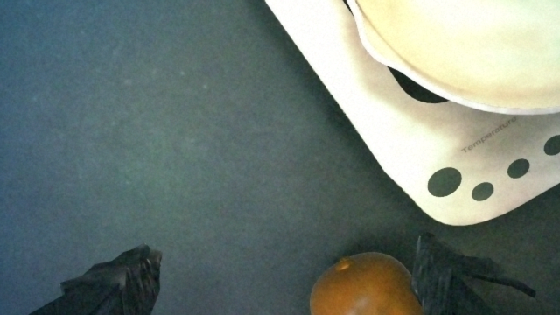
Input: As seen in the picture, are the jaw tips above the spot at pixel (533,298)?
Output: Yes
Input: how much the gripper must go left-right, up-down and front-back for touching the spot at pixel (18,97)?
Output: Left 4.1 inches, up 1.0 inches and forward 3.4 inches
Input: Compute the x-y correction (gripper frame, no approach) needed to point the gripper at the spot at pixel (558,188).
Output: Right 4.4 inches and down 0.4 inches
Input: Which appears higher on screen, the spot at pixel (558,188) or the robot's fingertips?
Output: The spot at pixel (558,188)
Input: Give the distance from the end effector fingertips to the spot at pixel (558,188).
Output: 5.5 inches
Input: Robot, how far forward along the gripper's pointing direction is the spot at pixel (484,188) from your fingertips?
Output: 2.3 inches
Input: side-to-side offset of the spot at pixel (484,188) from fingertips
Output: Right 2.8 inches
